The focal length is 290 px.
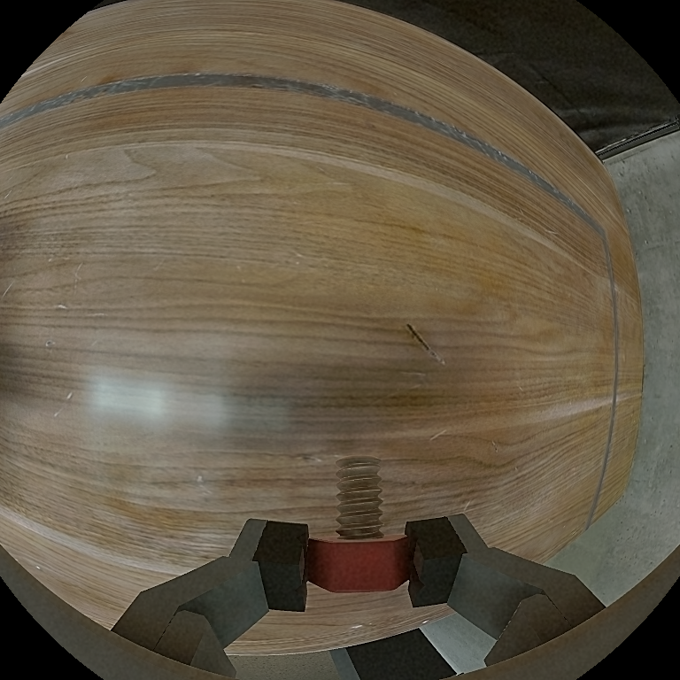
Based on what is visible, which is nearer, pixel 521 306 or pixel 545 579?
pixel 545 579

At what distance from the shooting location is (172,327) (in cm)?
13.5

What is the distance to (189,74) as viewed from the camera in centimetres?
13.7

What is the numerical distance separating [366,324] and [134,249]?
14.5cm

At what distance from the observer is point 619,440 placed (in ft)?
0.954

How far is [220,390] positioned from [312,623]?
0.197 metres

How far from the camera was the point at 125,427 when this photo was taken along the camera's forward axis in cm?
12.2

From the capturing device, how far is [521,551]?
207 millimetres

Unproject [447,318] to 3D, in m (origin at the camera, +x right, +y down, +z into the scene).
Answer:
(0.073, -0.015, 0.184)

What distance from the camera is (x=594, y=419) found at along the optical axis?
0.253 m

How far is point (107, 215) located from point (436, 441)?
260 millimetres

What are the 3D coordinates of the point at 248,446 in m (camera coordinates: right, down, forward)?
(-0.050, 0.058, 0.143)

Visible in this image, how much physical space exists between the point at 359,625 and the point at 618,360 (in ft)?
1.562

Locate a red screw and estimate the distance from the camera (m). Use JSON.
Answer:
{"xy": [347, 556], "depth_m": 0.048}

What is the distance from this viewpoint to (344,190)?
6.60 inches

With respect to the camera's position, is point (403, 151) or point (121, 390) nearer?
point (121, 390)

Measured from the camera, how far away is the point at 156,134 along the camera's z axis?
13.1cm

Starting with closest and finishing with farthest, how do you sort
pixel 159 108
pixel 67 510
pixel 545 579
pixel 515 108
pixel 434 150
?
1. pixel 545 579
2. pixel 67 510
3. pixel 159 108
4. pixel 434 150
5. pixel 515 108
